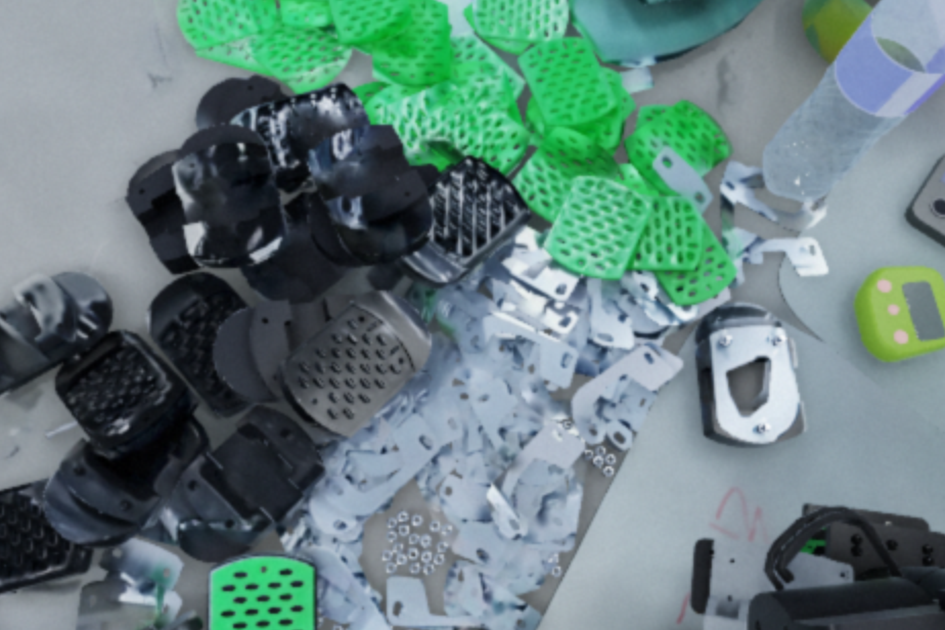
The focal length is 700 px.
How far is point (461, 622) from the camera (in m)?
0.461
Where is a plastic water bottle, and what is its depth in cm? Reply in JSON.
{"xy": [827, 146], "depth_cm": 48.8}
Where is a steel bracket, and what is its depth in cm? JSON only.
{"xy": [358, 504], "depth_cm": 47.2}
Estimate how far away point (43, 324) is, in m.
0.480
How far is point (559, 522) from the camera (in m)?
0.478
